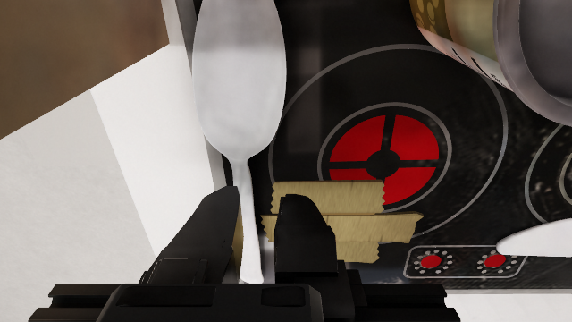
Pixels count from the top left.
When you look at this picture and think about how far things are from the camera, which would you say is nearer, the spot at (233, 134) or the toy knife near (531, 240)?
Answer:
It looks like the spot at (233, 134) is nearer.
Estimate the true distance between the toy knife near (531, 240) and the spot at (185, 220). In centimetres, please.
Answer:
roughly 18.9 cm
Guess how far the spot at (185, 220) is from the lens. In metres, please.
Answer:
I'd estimate 0.171 m.
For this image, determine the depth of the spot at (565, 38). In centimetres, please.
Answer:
Depth: 6.4 cm.
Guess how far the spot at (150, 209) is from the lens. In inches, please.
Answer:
Close to 6.6 in.
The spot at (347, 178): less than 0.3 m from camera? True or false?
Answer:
True.
